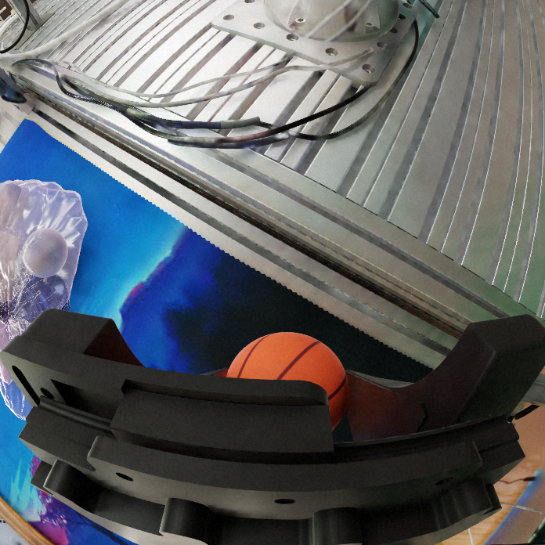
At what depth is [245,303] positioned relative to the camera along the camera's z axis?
0.300 m

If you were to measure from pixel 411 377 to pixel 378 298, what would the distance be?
9.4 cm

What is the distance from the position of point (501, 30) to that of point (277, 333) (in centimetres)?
61.0

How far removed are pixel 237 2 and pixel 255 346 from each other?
0.401 meters

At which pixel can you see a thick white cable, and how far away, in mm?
(52,45), 269 mm

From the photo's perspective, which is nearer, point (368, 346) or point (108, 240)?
point (368, 346)

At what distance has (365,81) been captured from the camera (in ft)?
0.807

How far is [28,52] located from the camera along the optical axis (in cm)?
26.7

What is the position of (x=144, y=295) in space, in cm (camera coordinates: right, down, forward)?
(-13.7, 2.8, 30.3)

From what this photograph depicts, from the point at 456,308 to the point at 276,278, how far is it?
0.575 feet

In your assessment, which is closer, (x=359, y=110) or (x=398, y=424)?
(x=398, y=424)

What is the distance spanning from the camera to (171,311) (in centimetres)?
30.1

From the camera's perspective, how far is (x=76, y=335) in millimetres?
47

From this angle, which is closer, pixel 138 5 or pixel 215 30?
pixel 215 30

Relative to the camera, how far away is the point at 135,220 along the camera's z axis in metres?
0.315

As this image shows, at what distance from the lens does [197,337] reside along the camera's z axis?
0.296 m

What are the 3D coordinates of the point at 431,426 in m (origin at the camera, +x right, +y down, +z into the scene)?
(0.038, 0.040, 0.061)

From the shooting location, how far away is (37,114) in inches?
14.13
